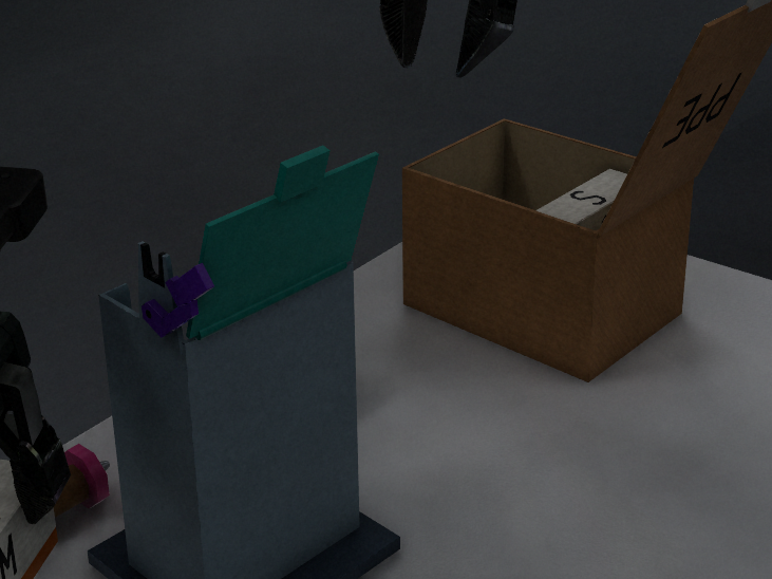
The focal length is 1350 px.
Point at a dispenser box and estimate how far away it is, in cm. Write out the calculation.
Pixel: (275, 478)
Opposite edges: (105, 362), (355, 362)
Apparent span = 355 - 105 = 250 px
Actual span ≈ 17.8 cm
Distance from the camera = focal length · actual span / apparent span = 1350 · 17.8 / 250 = 96.1 cm
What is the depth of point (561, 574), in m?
0.998
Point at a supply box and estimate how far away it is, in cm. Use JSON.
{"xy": [567, 283], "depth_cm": 120.7}
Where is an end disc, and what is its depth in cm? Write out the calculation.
Pixel: (80, 454)
Opposite edges: (79, 443), (98, 502)
Apparent span = √((98 - 79)² + (502 - 443)²) = 62 px
Actual span ≈ 4.9 cm
Distance from the camera = focal length · actual span / apparent span = 1350 · 4.9 / 62 = 106.7 cm
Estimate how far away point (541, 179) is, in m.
1.399
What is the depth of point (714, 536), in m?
1.030
